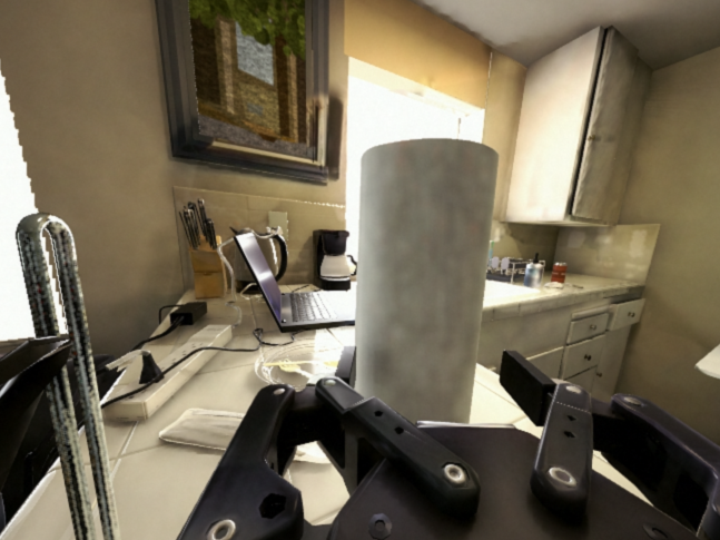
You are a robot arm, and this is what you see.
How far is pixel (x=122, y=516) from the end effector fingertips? ~287 mm.
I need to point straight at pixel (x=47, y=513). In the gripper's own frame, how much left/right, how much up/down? Left: 299 mm; down: 148 mm.
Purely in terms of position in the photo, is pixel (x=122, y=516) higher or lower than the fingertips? Lower.
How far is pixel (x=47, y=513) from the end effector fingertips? ~334 mm.
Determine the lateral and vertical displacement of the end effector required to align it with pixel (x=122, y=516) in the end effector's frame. Left: 241 mm; down: 154 mm.
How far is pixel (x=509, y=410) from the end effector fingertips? ~288 mm.
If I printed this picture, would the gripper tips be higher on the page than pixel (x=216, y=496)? Yes.
